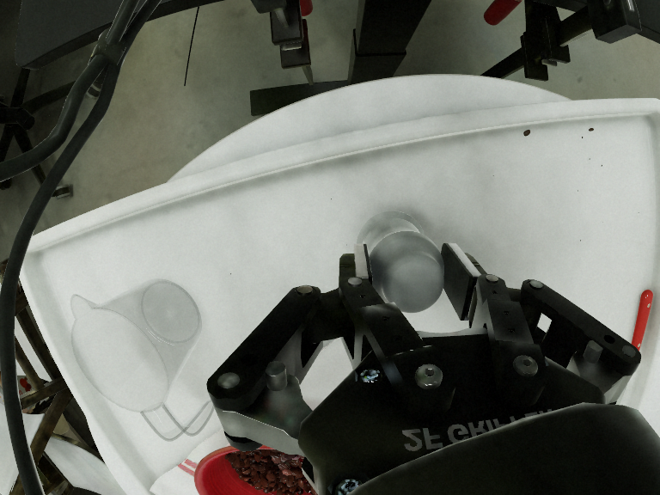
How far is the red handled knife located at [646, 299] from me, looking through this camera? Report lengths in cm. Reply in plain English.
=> The red handled knife located at [646, 299] sits about 23.1 centimetres away.
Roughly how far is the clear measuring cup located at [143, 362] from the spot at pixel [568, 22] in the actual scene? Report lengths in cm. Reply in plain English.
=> 41.0 centimetres or so.
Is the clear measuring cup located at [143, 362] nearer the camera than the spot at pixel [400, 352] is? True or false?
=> false
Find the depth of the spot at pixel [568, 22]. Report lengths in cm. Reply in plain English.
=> Somewhere near 15.1 centimetres.
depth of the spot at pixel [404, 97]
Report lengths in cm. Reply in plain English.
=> 21.6 centimetres from the camera.
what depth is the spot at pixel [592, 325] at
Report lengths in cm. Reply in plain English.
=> Maybe 8.9 centimetres.
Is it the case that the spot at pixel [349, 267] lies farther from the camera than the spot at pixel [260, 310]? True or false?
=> false
